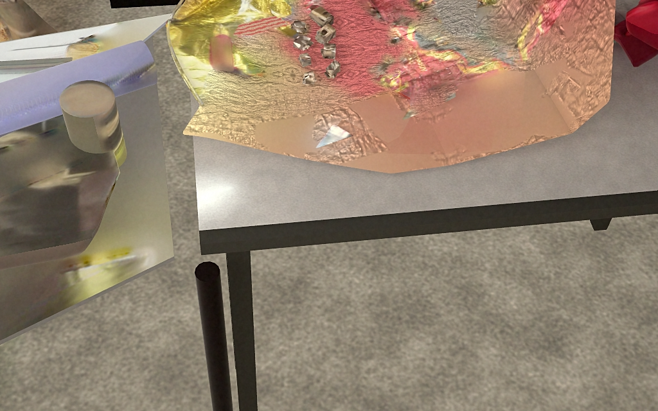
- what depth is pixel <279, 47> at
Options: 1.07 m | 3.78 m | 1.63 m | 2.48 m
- 1.63 m
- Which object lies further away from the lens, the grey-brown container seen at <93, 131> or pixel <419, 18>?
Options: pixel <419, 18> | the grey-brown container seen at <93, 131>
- pixel <419, 18>
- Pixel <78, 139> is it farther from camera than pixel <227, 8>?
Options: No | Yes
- No
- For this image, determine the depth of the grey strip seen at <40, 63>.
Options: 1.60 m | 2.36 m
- 1.60 m
